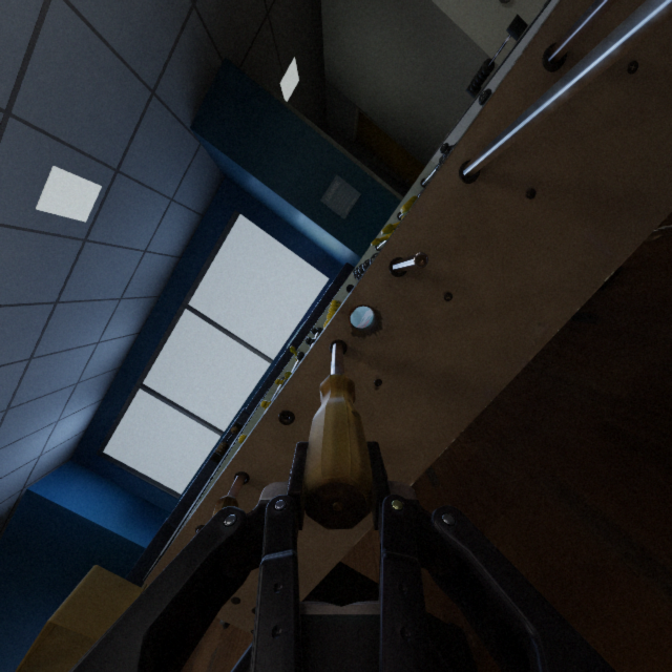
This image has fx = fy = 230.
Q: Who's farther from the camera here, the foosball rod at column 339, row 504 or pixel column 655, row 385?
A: pixel column 655, row 385
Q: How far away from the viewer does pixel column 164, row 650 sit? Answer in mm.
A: 72
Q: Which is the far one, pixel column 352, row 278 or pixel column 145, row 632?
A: pixel column 352, row 278
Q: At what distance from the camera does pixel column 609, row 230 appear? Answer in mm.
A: 326
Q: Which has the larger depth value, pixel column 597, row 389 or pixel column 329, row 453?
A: pixel column 597, row 389
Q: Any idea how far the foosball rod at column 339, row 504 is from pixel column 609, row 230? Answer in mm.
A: 491
